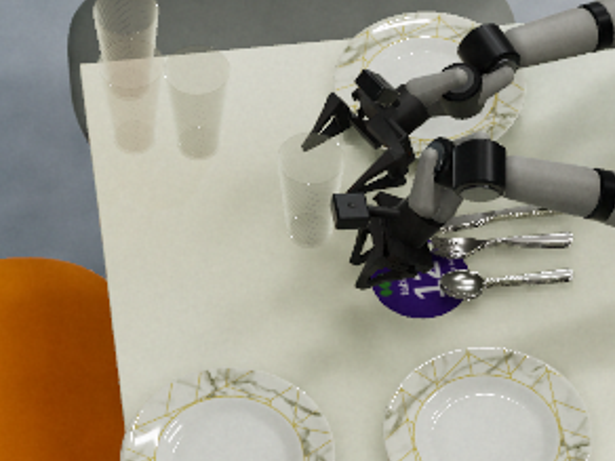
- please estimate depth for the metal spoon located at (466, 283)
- Roughly 3.86 m
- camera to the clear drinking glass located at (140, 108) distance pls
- Roughly 3.90 m
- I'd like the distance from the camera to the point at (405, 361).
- Roughly 3.80 m
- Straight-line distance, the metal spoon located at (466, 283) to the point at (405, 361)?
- Roughly 0.14 m
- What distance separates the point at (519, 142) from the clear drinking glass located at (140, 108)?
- Roughly 0.50 m
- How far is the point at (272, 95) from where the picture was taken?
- Roughly 4.06 m
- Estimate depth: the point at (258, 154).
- Roughly 3.99 m
